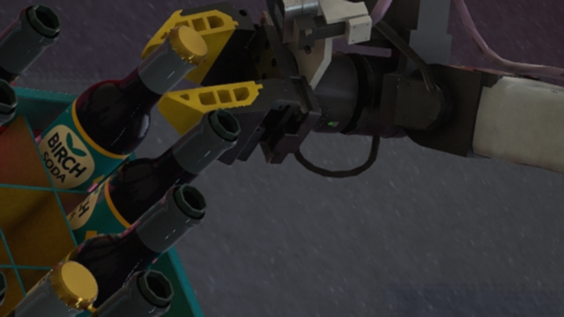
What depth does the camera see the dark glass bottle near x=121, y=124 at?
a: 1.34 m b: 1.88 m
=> a
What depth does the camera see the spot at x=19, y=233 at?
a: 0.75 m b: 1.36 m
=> b
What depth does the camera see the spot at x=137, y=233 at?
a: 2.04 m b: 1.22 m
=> b
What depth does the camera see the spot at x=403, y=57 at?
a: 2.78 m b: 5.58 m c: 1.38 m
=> c
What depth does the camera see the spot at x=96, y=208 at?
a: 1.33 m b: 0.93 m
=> a
